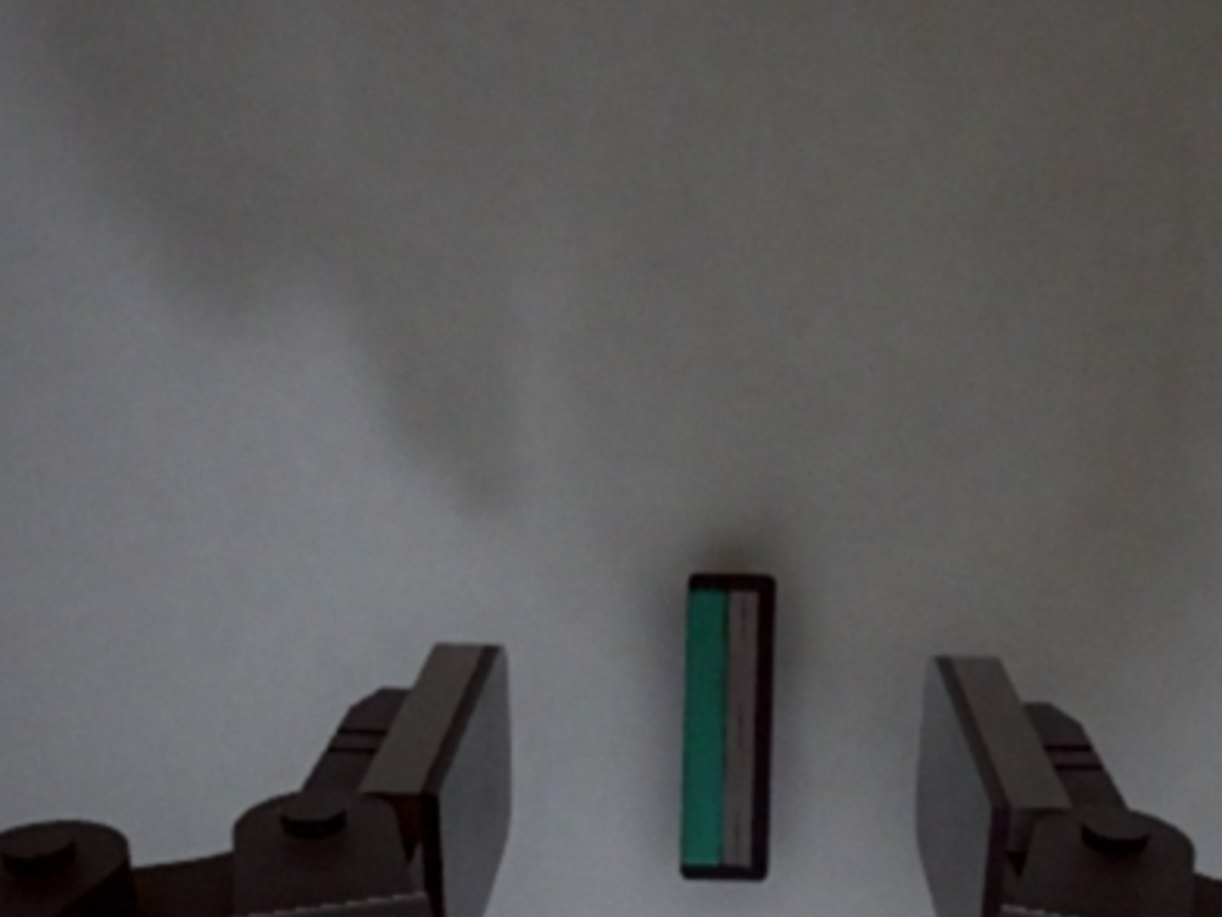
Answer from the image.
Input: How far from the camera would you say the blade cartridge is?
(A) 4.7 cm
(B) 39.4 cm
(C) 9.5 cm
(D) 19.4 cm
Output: (D)
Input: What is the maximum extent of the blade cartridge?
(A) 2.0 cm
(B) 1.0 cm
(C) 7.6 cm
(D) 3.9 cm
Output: (D)
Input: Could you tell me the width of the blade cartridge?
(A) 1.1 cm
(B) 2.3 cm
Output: (A)
